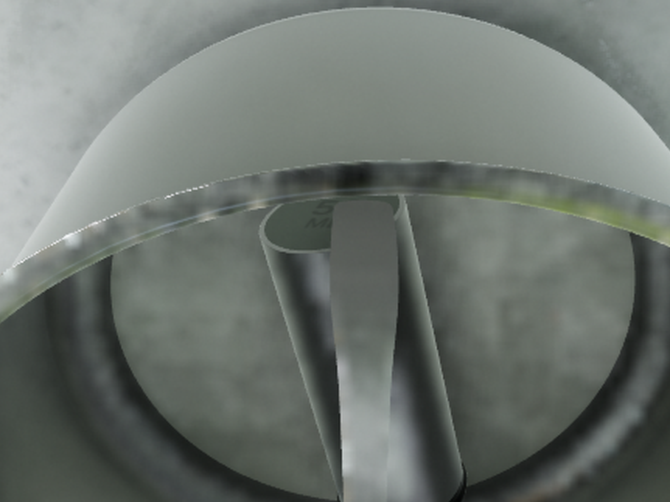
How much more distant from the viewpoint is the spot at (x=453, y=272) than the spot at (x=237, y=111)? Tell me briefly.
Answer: 8.3 cm farther.
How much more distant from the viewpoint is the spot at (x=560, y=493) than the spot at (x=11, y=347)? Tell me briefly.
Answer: 5.8 cm farther.
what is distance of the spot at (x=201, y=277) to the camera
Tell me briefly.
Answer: Roughly 22.7 cm from the viewpoint.
